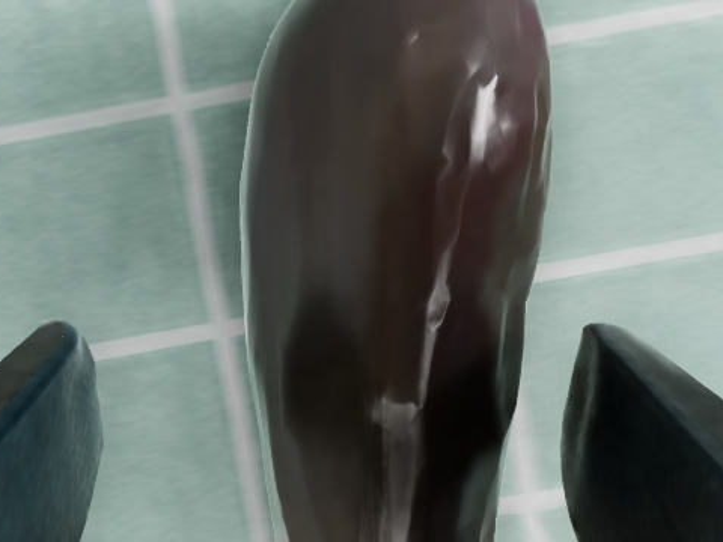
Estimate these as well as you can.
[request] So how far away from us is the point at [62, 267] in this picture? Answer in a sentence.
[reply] The depth of the point at [62, 267] is 14.9 cm.
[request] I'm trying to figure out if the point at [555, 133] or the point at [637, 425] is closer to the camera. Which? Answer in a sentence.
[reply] Of the two, the point at [555, 133] and the point at [637, 425], the one nearest the camera is the point at [637, 425].
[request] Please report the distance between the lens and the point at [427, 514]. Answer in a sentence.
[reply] The z-distance from the camera to the point at [427, 514] is 11.3 cm.
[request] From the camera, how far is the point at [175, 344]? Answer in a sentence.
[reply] The point at [175, 344] sits 15.0 cm from the camera.
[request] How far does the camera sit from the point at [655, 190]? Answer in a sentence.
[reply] Looking through the camera, the point at [655, 190] is about 15.0 cm away.
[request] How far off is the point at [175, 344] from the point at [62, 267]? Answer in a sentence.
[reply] The estimated distance from the point at [175, 344] to the point at [62, 267] is 2.3 cm.
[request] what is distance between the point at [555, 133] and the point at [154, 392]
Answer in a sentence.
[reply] Taking depth into account, the point at [555, 133] and the point at [154, 392] are 8.2 cm apart.
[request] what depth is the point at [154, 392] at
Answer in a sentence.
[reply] Relative to the camera, the point at [154, 392] sits at a depth of 15.1 cm.
